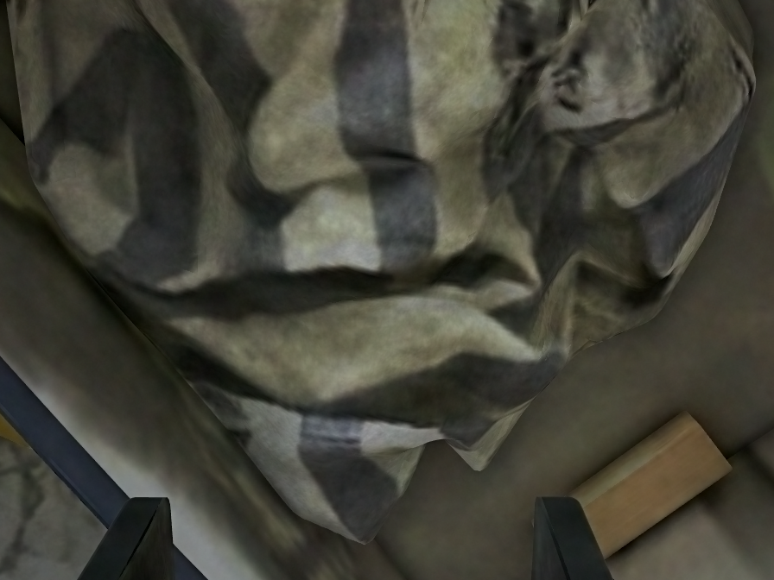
<question>The wooden block at (x=605, y=501) is on the left or the right of the end effector?</question>
<answer>right</answer>
<question>The spot at pixel (x=205, y=190) is on the left or the right of the end effector?</question>
<answer>left</answer>
<question>The spot at pixel (x=230, y=64) is on the left or the right of the end effector?</question>
<answer>left</answer>
<question>Where does the spot at pixel (x=230, y=64) lie vertically with respect to the gripper's line of approach, according to the wrist camera (mm)? Leave out the unit. Positive means down.</question>
<answer>-79</answer>
